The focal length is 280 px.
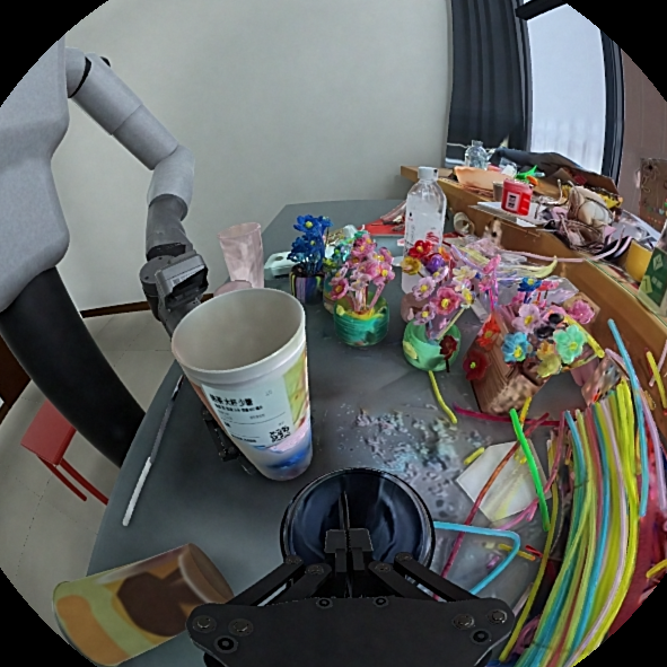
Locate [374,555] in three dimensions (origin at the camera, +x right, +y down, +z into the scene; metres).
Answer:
(0.020, 0.110, 0.108)

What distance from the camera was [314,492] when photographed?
13.7 centimetres

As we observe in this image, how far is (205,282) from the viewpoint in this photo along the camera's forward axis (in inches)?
8.83

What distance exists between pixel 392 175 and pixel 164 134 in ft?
4.509

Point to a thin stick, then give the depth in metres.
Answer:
[133, 500], 0.206 metres

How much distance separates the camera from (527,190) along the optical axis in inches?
14.27

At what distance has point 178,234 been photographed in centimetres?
34.4

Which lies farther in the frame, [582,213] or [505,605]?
[582,213]

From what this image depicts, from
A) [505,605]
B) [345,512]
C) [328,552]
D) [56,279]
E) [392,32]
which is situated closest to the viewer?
[505,605]

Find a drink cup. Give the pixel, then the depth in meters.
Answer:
[252, 338], 0.214 meters

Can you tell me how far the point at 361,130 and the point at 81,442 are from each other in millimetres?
2339

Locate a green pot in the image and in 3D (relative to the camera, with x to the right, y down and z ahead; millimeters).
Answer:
[428, 330], at (114, -4, 323)

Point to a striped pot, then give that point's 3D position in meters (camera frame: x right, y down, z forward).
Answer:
(309, 290), at (-0.039, -0.070, 0.453)

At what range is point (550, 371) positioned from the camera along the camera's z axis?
0.189m

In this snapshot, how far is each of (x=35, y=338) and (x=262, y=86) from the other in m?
1.661

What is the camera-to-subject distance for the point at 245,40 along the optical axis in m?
0.901

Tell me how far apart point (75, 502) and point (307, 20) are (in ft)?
9.003

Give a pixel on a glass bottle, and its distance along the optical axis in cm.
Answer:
(648,299), 17.6 cm

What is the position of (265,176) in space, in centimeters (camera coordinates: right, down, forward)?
(-40.5, -93.9, 146.4)

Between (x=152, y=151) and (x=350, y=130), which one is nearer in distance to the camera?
(x=152, y=151)

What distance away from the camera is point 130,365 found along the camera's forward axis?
1.513m

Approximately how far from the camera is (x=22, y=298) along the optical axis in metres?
0.185
